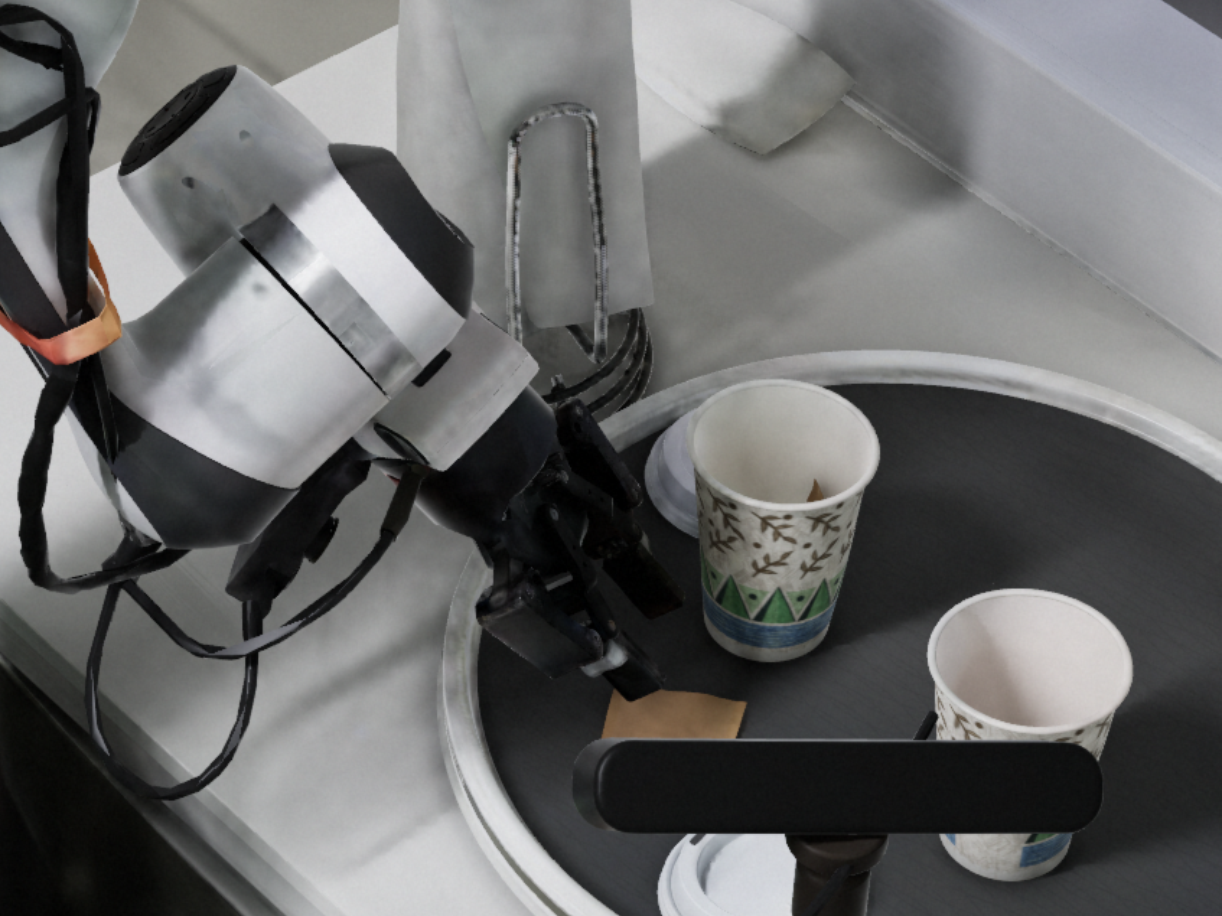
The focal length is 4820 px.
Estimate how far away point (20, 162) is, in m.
1.883
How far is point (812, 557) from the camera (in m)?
2.218
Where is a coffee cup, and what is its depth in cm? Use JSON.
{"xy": [758, 576], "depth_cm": 222.5}
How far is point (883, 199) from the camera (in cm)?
256.5
